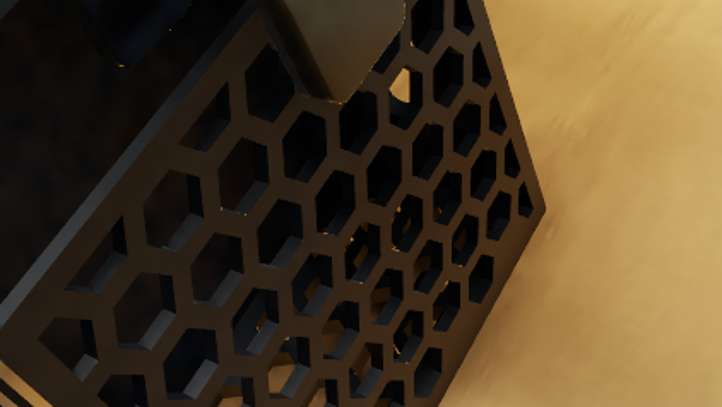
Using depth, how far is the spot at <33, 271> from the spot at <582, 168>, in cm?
19.4 cm or so.
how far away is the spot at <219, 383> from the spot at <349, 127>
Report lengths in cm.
~13.3 cm
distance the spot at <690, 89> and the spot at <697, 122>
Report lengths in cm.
Best guess: 1.4 cm.
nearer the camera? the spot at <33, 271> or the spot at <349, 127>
The spot at <33, 271>, I think.
